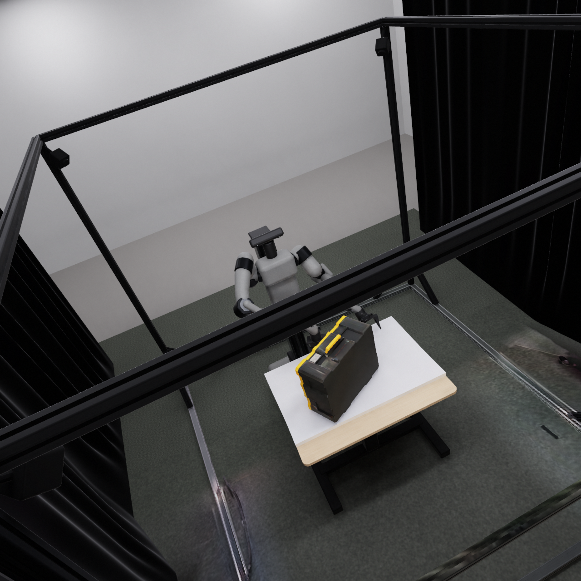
**Question:** From where this photo was taken, how far away is pixel 73,496? A rough figure will do. Write numbers in words.
**Answer:** one hundred seventy centimetres

**Question:** From where this photo was taken, how far away is pixel 527,130? A rough figure will do. Write numbers in words.
**Answer:** two hundred forty-one centimetres

**Question:** From where this photo was taken, how far away is pixel 492,52? A rough figure will do. Write numbers in words.
**Answer:** two hundred forty-six centimetres

**Question:** From where this photo was taken, how far away is pixel 47,471? A rough figure will do. Write numbers in words.
**Answer:** sixty-six centimetres

**Question:** From where this photo was taken, how far away is pixel 98,568? A rough figure will do. Write numbers in words.
**Answer:** one hundred forty-six centimetres

**Question:** From where this photo was taken, how far away is pixel 363,575? A rough figure will do. Write numbers in words.
**Answer:** two hundred four centimetres

**Question:** Now find how far pixel 527,130 is from pixel 297,249. A rough figure will do. Write numbers in words.
**Answer:** one hundred forty-six centimetres

**Question:** How far into the scene is pixel 297,249, counting from the camera? A rough figure will do. Write numbers in words.
**Answer:** two hundred thirty centimetres

